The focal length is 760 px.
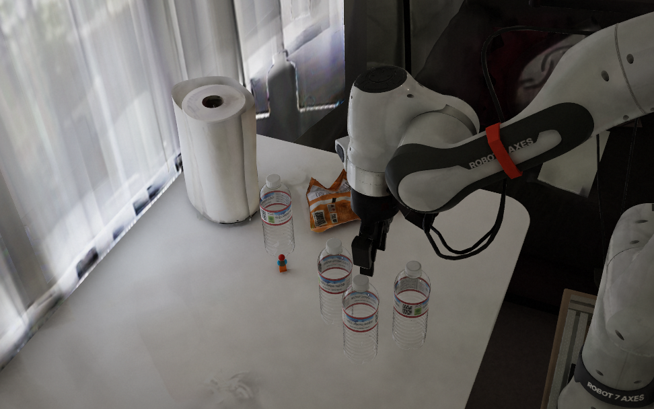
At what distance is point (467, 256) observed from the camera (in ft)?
3.135

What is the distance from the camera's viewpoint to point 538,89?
2324 millimetres

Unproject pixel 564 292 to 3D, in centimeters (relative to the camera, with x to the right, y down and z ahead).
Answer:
(48.4, 18.0, 154.3)

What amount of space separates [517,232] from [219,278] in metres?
0.635

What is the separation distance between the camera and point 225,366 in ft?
4.528

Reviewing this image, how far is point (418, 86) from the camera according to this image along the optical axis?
99.7 centimetres

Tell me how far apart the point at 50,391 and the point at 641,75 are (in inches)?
43.11

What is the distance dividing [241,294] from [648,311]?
2.618 feet

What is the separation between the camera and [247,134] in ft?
5.008

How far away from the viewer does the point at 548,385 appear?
4.511ft

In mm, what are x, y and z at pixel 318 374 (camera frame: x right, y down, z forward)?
(-15, 305, 1362)

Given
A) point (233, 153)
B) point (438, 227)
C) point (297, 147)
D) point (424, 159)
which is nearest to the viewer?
point (424, 159)

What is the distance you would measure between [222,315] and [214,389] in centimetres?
16.9

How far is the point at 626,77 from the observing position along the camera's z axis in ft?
2.735

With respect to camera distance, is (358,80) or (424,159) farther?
(358,80)

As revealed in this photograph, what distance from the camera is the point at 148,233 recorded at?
5.415 feet

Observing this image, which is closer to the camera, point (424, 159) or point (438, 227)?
point (424, 159)
